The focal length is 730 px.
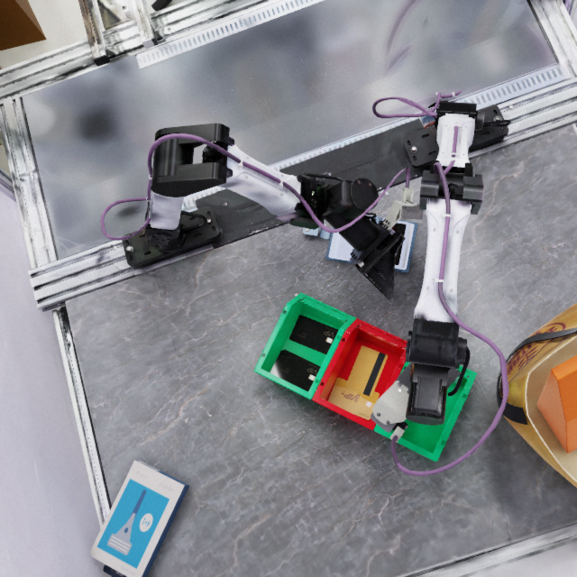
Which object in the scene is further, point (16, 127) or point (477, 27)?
point (16, 127)

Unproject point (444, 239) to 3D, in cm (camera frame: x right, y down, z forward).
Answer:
(22.5, -7.1, 105.8)

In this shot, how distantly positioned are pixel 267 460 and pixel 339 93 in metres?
0.769

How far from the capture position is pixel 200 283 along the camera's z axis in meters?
1.495

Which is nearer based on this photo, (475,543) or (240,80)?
(475,543)

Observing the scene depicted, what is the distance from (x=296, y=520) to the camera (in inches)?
52.93

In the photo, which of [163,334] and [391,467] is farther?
[163,334]

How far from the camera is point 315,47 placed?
1.589m

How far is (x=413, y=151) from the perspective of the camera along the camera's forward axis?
1.463 meters

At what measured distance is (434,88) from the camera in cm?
152.2

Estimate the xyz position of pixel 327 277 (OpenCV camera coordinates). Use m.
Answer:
(0.078, -0.022, 1.456)

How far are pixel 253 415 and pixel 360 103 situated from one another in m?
0.680

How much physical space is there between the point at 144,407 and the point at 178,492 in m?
0.186

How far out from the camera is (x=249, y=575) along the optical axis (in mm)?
1332

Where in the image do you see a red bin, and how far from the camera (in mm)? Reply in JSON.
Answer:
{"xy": [376, 341], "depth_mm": 1392}

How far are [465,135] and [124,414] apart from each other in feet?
2.719

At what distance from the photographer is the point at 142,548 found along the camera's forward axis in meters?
1.341

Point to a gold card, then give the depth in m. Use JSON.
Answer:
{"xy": [370, 363], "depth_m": 1.393}

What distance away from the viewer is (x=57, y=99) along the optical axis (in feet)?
5.434

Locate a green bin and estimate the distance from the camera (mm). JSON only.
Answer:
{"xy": [340, 324], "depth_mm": 1409}

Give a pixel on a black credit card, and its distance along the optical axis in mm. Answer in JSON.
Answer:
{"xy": [319, 341], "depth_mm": 1421}
